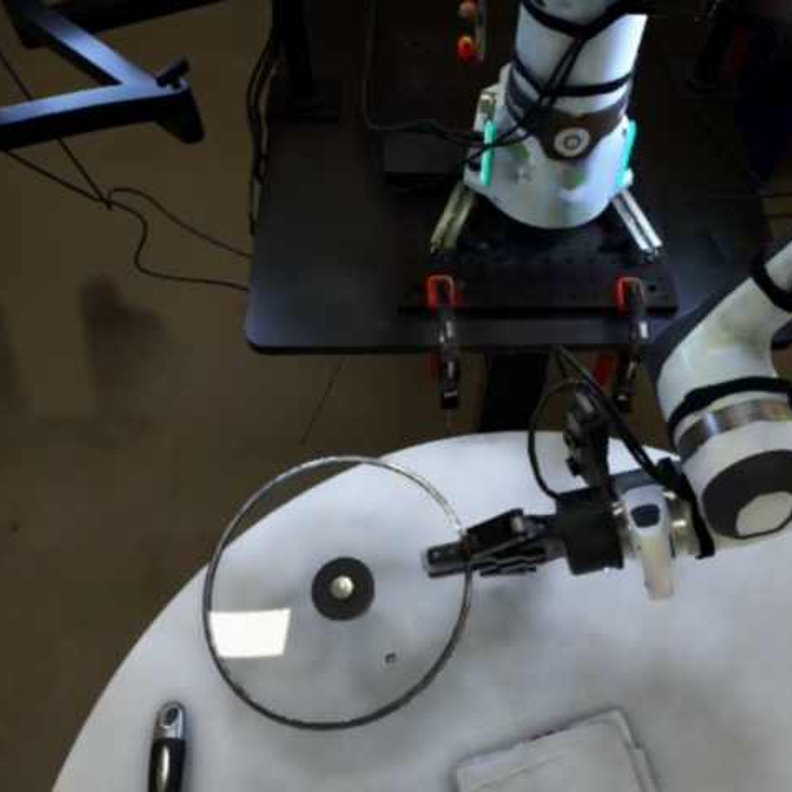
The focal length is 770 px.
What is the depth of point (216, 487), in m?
1.583
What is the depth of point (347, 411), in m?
1.690
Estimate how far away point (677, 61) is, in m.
1.050
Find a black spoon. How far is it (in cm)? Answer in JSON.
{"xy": [165, 751], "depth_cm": 66.7}
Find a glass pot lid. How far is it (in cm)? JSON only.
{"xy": [365, 641], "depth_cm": 68.8}
